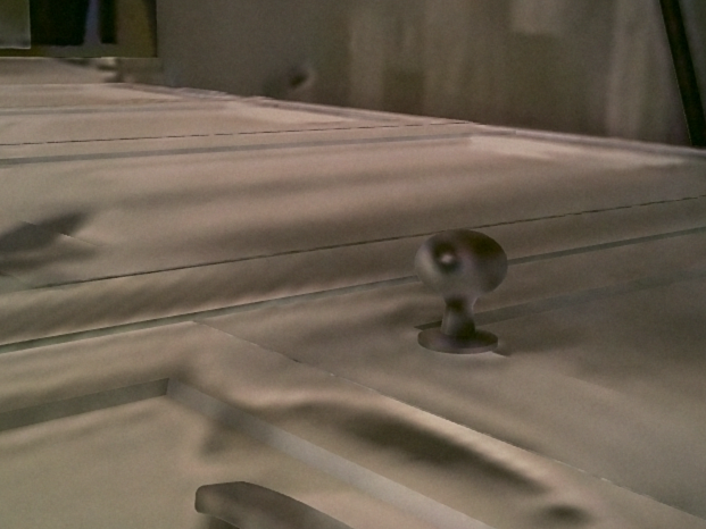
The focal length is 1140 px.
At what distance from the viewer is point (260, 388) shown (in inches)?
12.93

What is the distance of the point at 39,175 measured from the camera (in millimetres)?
774

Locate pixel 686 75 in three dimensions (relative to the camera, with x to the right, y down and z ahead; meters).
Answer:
(0.314, -0.179, 1.062)

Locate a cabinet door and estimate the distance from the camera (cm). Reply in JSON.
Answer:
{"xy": [155, 203], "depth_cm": 67.1}

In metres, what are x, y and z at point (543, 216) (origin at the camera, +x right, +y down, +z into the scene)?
(0.108, -0.027, 0.639)

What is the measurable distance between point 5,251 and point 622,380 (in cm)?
28.6

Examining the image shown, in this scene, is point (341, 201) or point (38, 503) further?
point (341, 201)

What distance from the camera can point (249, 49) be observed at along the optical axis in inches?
63.96

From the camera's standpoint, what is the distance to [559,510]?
0.249 meters

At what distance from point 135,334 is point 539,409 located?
0.467ft

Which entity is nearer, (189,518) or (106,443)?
(189,518)

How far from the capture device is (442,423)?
0.302 metres

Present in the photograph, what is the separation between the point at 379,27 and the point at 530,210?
800 mm

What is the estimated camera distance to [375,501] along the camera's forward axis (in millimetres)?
262

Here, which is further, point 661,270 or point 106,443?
point 661,270

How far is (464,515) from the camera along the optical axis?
246mm

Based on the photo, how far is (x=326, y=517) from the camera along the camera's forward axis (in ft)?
0.671

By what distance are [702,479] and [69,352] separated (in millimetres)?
197
